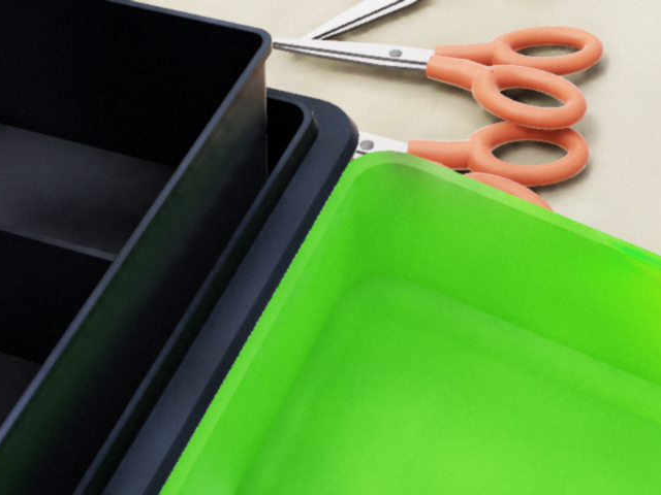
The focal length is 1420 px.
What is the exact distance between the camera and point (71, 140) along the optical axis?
307 mm

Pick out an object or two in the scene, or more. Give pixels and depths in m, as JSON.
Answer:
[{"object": "orange scissors", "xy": [506, 71], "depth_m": 0.398}]

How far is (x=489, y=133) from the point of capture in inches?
15.18

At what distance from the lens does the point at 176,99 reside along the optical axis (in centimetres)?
28.7

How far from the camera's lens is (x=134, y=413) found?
23.4cm

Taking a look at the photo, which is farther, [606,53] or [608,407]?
[606,53]

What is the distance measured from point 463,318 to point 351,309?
24 mm

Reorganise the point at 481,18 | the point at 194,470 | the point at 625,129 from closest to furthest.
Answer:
the point at 194,470, the point at 625,129, the point at 481,18

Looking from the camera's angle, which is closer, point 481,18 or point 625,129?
point 625,129

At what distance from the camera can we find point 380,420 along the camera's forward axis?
28.4cm

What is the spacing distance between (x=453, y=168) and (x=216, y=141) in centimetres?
13.8

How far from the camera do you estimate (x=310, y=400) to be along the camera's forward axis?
284 millimetres

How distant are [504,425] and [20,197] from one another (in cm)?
11.1

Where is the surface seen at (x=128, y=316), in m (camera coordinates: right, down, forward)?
(-0.034, 0.012, 0.241)

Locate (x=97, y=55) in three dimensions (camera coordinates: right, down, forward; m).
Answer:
(-0.047, -0.039, 0.289)

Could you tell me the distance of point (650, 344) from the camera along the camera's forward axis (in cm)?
28.8

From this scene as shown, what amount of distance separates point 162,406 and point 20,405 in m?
0.03

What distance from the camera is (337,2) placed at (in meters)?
0.44
